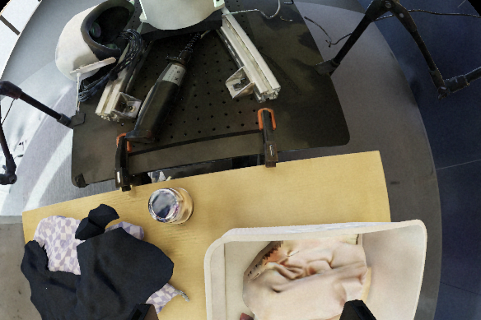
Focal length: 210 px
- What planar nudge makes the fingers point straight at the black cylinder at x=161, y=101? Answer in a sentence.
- Slide 13.7 centimetres left and 16.0 centimetres up.
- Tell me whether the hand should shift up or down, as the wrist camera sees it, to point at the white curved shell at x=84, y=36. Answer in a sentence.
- Move the hand up.
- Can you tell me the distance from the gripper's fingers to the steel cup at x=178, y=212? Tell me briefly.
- Roughly 21.3 centimetres.
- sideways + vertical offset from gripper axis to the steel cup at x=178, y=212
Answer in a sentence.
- Shift 9.1 centimetres left and 1.4 centimetres down.
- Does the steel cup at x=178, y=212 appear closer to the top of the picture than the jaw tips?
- Yes.
